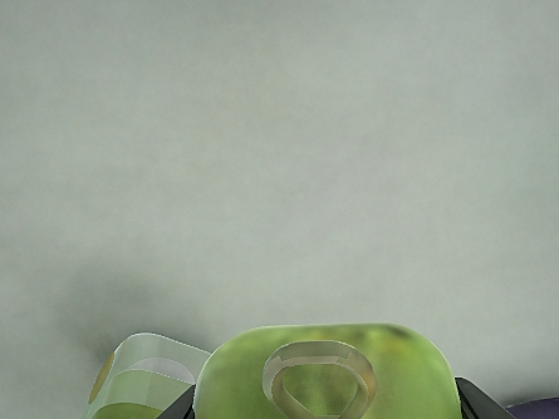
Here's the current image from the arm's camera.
Which is nearer to the camera, would you say: the surface at x=38, y=360 or the surface at x=57, y=163?
=> the surface at x=57, y=163
Give me the depth of the surface at x=265, y=381.
=> 6.2 cm
Find the distance between the surface at x=38, y=360 and the surface at x=265, y=381.
=> 18.3 cm
Estimate, in the real 3D scene, the distance from the surface at x=1, y=151 to the surface at x=390, y=197.
=> 11.3 cm
Looking at this photo, what's the depth of the surface at x=1, y=151?
=> 14.7 cm
